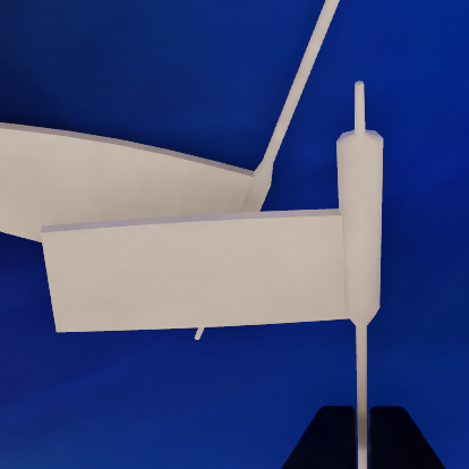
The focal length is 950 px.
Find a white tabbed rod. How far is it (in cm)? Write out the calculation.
Pixel: (295, 262)
Edge pixels: (48, 286), (379, 293)
Size in the image = sqrt((379 - 48)^2 + (293 - 286)^2) = 331 px
True size: about 2.9 cm
Depth = focal length * true size / size in the image = 950 * 2.9 / 331 = 8.3 cm
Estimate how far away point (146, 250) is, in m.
0.079
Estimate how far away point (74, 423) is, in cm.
13.0
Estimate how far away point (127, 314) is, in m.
0.087
